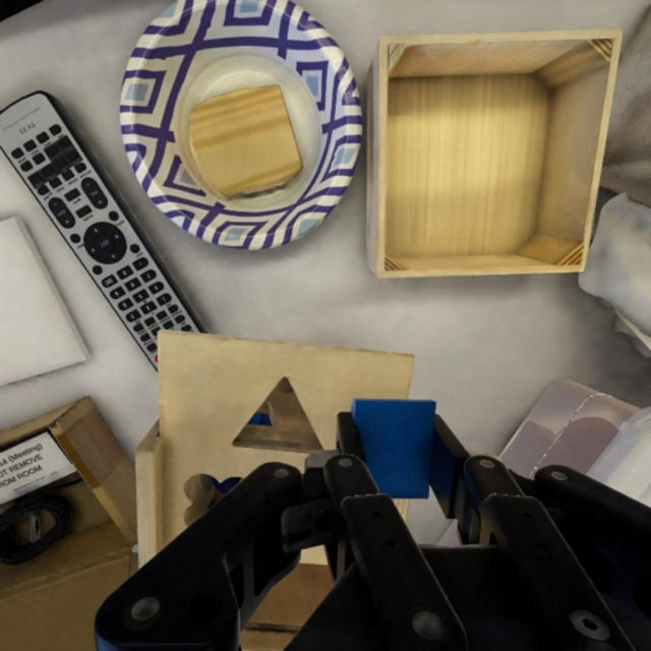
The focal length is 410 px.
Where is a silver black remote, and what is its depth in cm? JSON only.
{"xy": [101, 249], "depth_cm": 29.0}
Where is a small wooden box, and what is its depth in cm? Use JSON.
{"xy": [453, 155], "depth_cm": 29.3}
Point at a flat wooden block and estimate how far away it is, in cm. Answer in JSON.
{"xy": [245, 128], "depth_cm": 28.1}
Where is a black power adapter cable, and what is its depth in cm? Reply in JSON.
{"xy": [28, 551], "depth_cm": 36.9}
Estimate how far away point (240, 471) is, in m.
0.22
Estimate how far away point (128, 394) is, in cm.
34.7
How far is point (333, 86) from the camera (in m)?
0.26
